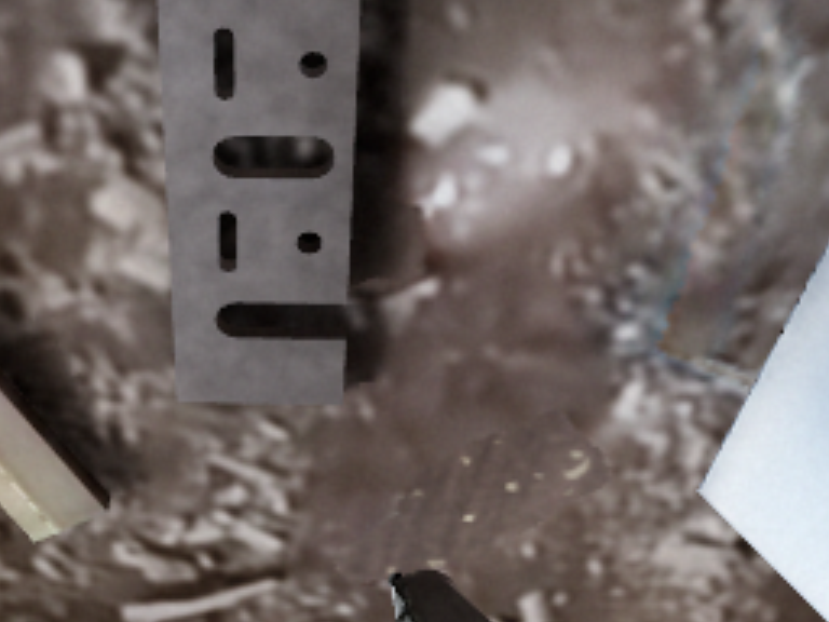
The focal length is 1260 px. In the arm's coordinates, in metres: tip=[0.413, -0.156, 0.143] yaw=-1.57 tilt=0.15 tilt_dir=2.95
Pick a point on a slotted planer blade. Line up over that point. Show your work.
Slotted planer blade: pixel (286, 102)
Where the gripper would land: (212, 306)
Gap right in the image ≈ 0.010 m
Gap up in the image ≈ 0.031 m
Image right, in the arm's axes = (cos(yaw), sin(yaw)) = (cos(-1.57), sin(-1.57)) = (0.001, -1.000)
Image up, in the arm's axes = (-sin(yaw), cos(yaw)) = (1.000, 0.001)
Move = gap right × image right + gap up × image up = 0.010 × (0.001, -1.000) + 0.031 × (1.000, 0.001) = (0.031, -0.010) m
Goal = tip + move = (0.413, -0.156) + (0.031, -0.010) = (0.444, -0.166) m
Length of the move = √(0.031² + (-0.010)²) = 0.033 m
Lined up already (within 0.02 m)? 0.033 ≥ 0.02, so no
